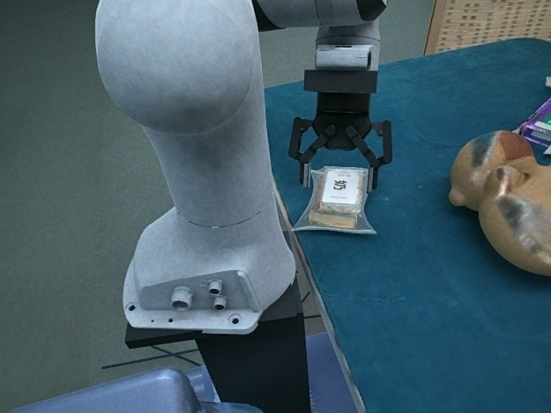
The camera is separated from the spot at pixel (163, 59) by 24.2 cm.
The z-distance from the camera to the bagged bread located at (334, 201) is 61.0 cm.
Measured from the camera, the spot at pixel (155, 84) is 25.0 cm away.
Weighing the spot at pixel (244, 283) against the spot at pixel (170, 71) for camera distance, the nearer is the spot at pixel (170, 71).
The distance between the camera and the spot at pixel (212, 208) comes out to 41.9 cm.
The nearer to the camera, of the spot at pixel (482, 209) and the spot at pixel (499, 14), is the spot at pixel (482, 209).
